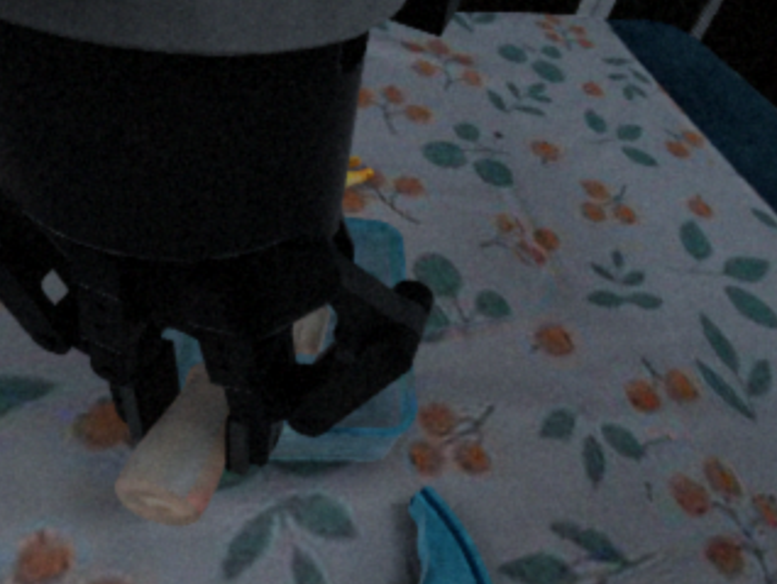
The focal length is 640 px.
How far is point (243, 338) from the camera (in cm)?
16.8
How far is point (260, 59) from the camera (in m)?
0.101
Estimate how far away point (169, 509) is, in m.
0.208
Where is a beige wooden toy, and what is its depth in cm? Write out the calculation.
Location: (194, 443)
Edge pixels: (153, 427), (222, 473)
Span in the image = sqrt((222 - 153)^2 + (473 - 427)^2) = 83 px
Actual span ≈ 2.7 cm
Depth = focal length * actual span / span in the image = 640 * 2.7 / 83 = 20.8 cm
